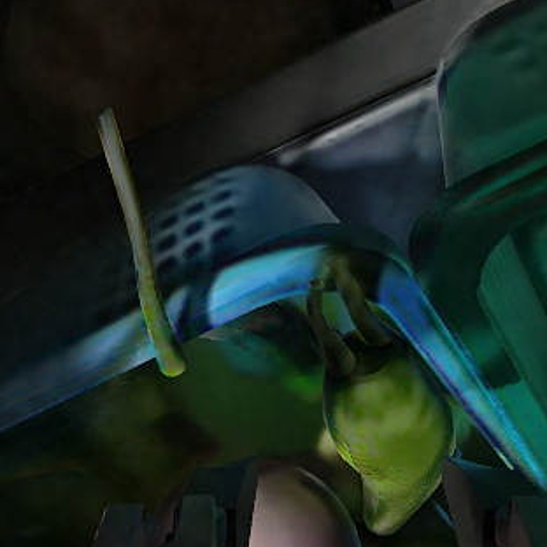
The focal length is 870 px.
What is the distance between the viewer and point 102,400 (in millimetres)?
277

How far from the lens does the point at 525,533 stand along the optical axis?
13.7 cm

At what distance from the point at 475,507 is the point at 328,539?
11.6cm

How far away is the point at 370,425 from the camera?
0.253 meters

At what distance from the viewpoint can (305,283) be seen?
22.1 cm

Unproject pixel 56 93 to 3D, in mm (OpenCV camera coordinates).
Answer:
(-143, -118, 585)

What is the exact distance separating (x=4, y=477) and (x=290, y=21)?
1.240 feet

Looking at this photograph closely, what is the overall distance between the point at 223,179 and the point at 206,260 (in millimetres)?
50

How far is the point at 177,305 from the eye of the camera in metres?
0.227

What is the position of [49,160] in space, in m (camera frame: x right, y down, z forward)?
(-0.161, -0.081, 0.638)

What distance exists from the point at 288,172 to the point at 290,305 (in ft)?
0.182

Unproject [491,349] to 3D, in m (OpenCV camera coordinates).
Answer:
(0.062, 0.022, 0.248)

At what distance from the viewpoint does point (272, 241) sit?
0.222 m

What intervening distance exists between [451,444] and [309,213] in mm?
92

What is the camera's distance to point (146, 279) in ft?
0.616

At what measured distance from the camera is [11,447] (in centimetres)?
28.7

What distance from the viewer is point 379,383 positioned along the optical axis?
0.799 ft
